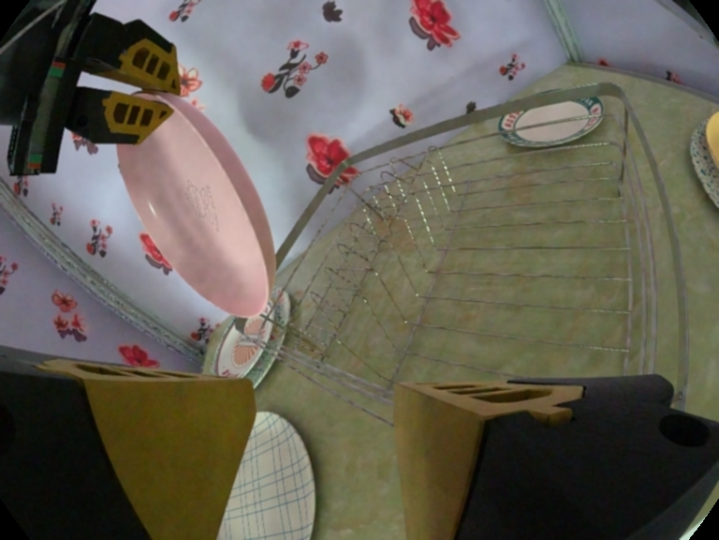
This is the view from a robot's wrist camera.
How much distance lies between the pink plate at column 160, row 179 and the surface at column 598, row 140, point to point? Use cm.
51.2 centimetres.
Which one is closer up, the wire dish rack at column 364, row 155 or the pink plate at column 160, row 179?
The pink plate.
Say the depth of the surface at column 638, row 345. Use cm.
14.7 centimetres.
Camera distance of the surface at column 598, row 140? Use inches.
10.7 inches.
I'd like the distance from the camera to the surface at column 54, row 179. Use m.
0.378 metres.
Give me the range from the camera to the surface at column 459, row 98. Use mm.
465 millimetres.
